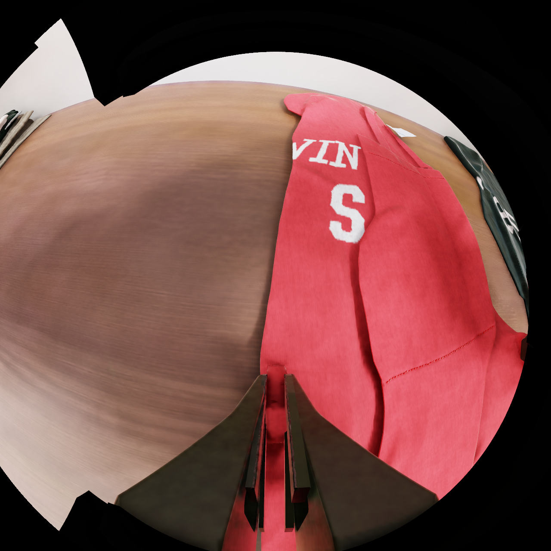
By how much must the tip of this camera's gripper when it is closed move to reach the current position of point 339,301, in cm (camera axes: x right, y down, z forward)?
(3.2, -3.4, 2.3)

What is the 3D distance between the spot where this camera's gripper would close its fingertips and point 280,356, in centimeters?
1.4

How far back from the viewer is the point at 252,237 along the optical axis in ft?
0.456

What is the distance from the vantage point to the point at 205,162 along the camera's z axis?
6.48 inches

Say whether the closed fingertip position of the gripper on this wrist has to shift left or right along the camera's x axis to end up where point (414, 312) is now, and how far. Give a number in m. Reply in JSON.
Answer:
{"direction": "right", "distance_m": 0.079}

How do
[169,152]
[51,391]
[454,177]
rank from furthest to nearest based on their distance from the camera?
[454,177]
[169,152]
[51,391]

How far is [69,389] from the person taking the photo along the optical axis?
0.083 meters

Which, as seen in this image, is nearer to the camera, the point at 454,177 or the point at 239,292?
the point at 239,292

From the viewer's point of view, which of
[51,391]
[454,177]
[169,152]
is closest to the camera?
[51,391]

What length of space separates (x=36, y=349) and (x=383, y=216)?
0.820ft

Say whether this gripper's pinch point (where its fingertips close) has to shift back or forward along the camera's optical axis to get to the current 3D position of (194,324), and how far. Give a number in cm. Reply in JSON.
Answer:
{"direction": "forward", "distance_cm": 2.1}

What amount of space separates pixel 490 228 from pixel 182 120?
378 millimetres

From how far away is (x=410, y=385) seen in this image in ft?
0.329

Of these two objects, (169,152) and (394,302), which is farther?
(169,152)

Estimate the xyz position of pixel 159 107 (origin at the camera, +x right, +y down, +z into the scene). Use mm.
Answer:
(-144, -207, 207)

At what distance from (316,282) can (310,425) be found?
0.081 meters

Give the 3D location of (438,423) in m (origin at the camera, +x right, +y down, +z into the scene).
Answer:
(0.094, 0.085, 0.090)

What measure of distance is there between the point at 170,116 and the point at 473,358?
355mm

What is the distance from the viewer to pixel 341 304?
11.4cm

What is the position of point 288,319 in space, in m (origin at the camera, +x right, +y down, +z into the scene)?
(0.007, 0.022, 0.113)

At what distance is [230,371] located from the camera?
0.346 feet

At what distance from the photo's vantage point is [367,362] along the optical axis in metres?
0.108

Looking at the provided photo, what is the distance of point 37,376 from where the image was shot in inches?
3.13

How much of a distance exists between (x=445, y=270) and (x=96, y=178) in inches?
11.52

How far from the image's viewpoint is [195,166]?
0.162m

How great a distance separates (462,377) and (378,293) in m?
0.086

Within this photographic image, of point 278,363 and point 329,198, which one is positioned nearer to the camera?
point 278,363
